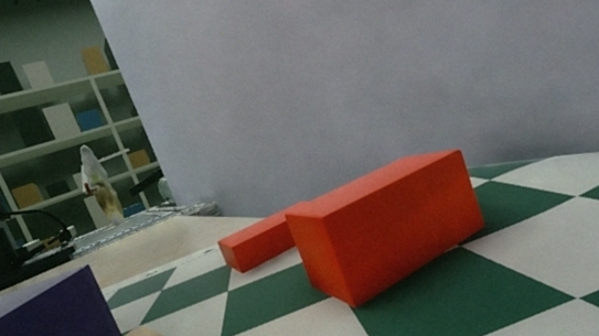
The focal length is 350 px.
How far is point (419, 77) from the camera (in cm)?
19.8
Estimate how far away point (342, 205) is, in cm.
9.1
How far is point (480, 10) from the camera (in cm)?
16.0
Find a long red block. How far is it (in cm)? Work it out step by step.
Location: (397, 214)
Opposite edges: (304, 267), (473, 188)
Size in pixels = sqrt((473 - 304)^2 + (267 - 188)^2) = 187 px
Real size: about 5.6 cm
Depth = focal length * real size / size in pixels = 350 * 5.6 / 187 = 10.5 cm
